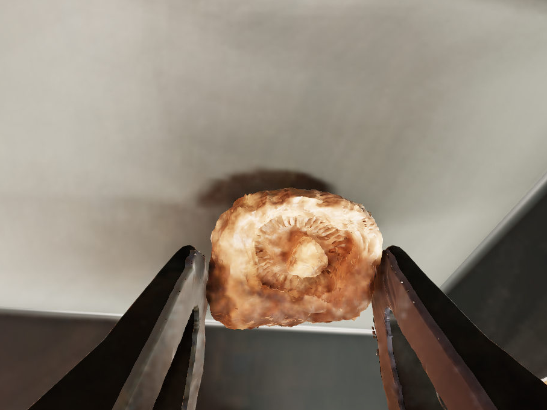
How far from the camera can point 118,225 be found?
0.128m

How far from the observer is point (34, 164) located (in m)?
0.107

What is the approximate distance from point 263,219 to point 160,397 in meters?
0.044

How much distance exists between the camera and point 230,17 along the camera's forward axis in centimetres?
7.7

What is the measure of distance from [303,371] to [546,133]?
134 millimetres

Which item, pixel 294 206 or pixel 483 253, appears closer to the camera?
pixel 294 206

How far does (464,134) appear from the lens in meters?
0.099

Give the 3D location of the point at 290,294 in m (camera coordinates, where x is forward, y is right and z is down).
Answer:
(0.096, 0.004, 0.022)

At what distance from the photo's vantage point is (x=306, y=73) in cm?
8.6

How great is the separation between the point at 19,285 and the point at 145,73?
121 millimetres

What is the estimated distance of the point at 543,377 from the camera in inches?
4.51

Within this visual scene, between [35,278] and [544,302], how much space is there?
178 mm

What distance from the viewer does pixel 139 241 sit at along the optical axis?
0.134 m

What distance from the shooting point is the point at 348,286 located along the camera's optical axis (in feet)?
0.298

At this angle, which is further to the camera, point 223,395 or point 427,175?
point 223,395

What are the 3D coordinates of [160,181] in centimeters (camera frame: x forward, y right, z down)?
(11.2, -3.2, -0.7)
